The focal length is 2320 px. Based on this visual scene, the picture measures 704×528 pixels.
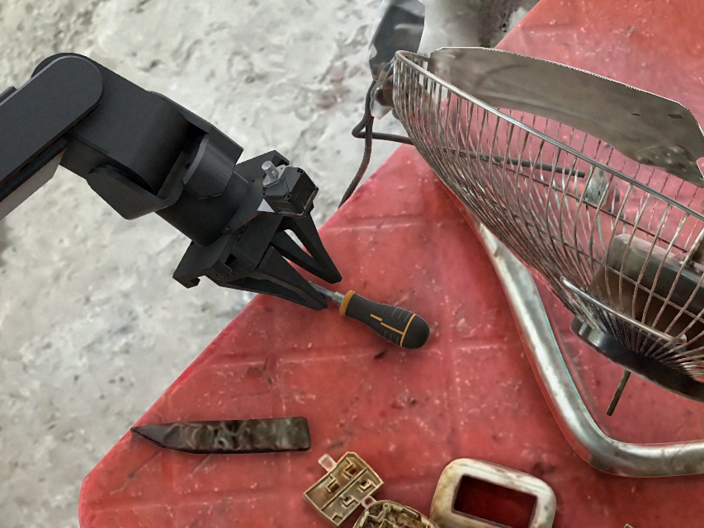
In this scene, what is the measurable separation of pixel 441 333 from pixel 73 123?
0.312 meters

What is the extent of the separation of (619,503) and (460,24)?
3.281ft

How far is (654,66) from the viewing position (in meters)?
1.778

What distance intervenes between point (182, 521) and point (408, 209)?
29.1cm

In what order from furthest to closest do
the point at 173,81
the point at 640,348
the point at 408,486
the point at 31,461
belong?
the point at 173,81
the point at 31,461
the point at 408,486
the point at 640,348

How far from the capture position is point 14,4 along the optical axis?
2524 millimetres

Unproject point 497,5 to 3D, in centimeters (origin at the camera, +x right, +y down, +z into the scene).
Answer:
(15.9, -28.3, 254.0)

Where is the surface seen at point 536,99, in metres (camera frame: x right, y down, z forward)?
(0.114, -0.102, 1.433)

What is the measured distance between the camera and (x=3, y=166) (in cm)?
153.8

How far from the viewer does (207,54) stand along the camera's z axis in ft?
8.208

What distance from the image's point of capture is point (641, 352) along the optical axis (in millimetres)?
1410

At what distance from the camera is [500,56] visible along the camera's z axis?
1398 mm

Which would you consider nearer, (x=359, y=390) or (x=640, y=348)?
(x=640, y=348)

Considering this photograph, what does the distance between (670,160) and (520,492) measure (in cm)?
30.4

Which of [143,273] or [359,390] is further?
[143,273]

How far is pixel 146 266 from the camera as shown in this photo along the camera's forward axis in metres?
2.387

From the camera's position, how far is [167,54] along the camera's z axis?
2501mm
